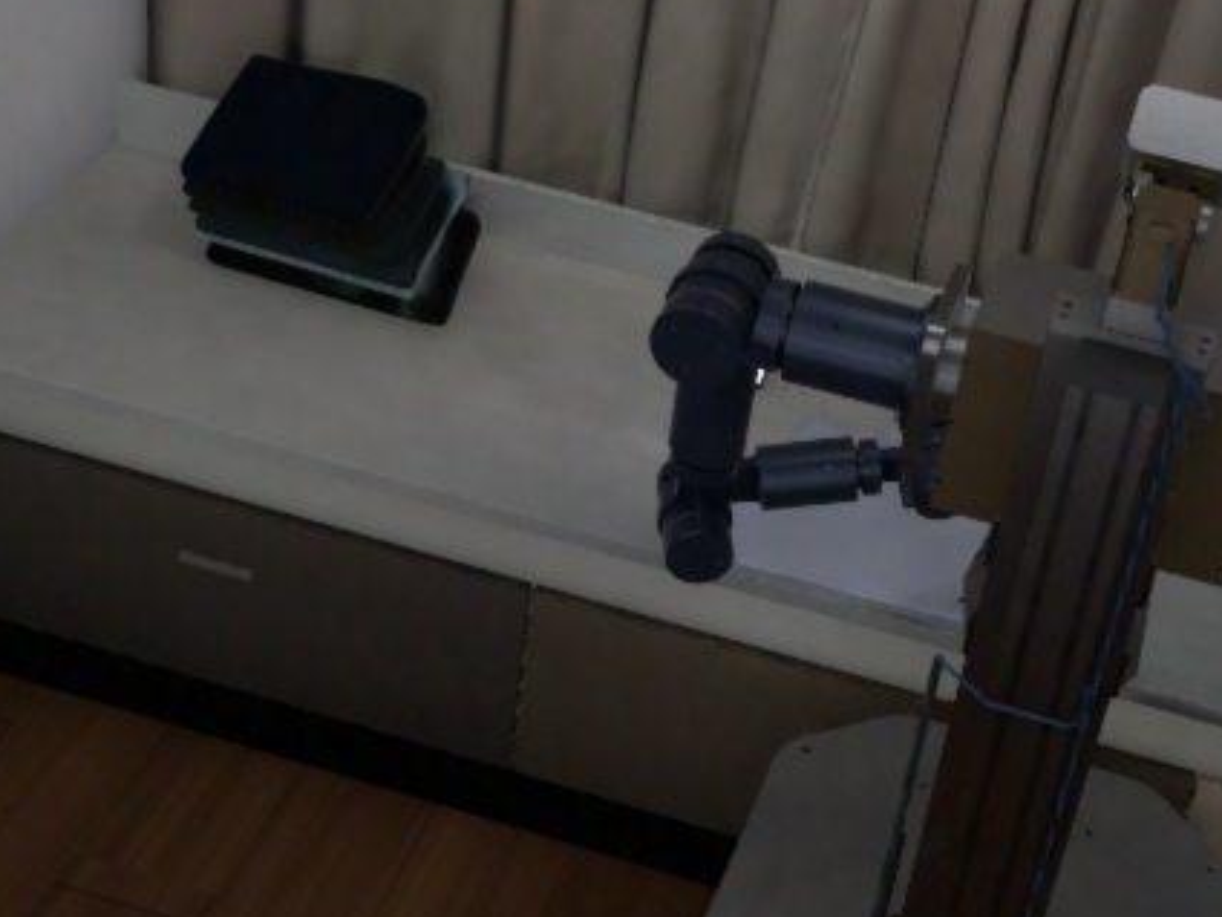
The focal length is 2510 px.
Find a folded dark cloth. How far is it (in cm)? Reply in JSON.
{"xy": [306, 168], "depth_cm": 330.4}
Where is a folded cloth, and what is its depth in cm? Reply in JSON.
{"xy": [448, 206], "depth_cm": 341.3}
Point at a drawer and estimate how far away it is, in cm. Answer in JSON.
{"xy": [404, 641], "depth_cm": 320.0}
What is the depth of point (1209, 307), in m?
2.395
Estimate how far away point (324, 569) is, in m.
3.171
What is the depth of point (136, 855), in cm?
320.2
